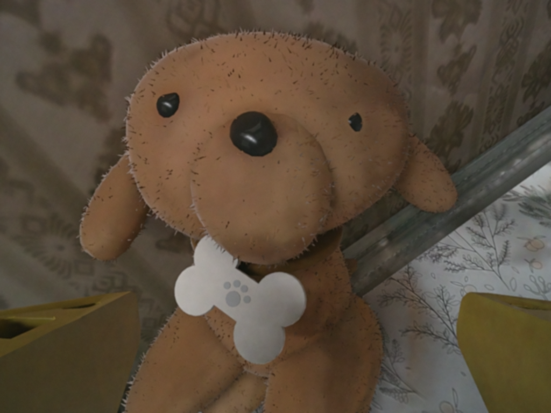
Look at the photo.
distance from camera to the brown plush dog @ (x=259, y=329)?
That's 14.6 centimeters.
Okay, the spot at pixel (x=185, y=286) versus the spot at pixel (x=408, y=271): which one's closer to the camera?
That would be the spot at pixel (x=185, y=286).
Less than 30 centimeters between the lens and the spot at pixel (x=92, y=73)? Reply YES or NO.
YES
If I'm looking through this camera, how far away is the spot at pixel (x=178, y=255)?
The spot at pixel (x=178, y=255) sits about 29.1 centimeters away.
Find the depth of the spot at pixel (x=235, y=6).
Approximately 20.7 centimeters.
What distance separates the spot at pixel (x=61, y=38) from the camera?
Approximately 17.5 centimeters.
